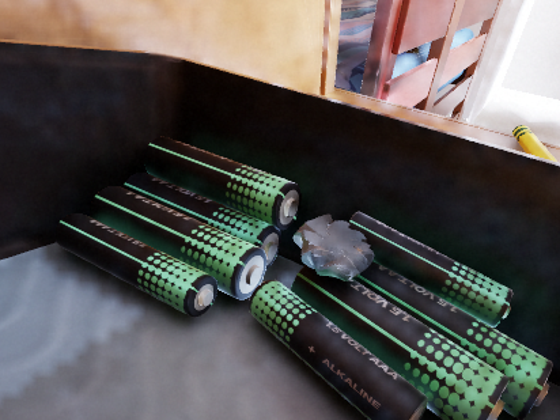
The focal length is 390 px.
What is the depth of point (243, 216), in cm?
11.1
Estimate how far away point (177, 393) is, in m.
0.073
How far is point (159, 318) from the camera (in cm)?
8.9
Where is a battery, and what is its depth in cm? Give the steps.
Position in the image: (105, 241)
Endpoints: (126, 281), (145, 243)
Apparent size = √((145 - 126)² + (281 - 243)²) = 42 px
True size ≈ 1.0 cm
Depth = focal length · true size / apparent size = 390 · 1.0 / 42 = 9.3 cm
